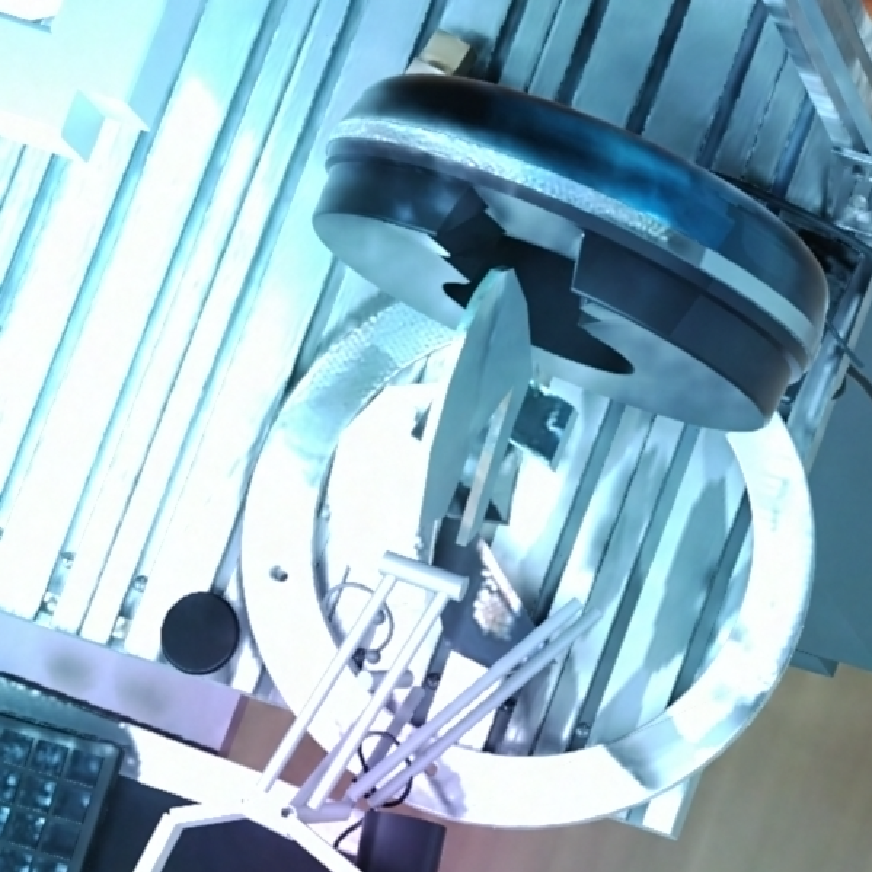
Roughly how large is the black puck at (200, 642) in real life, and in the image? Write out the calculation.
Physical span ≈ 4.3 cm
Edges: (200, 591), (200, 675)
Apparent span = 675 - 591 = 84 px
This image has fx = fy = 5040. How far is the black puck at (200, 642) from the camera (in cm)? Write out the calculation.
Depth = focal length * physical span / apparent span = 5040 * 4.3 / 84 = 258.0 cm
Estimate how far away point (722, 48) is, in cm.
254.1
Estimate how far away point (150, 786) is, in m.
2.52
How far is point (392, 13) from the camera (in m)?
2.57
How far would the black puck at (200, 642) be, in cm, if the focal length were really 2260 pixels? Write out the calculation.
Depth = focal length * physical span / apparent span = 2260 * 4.3 / 84 = 115.7 cm
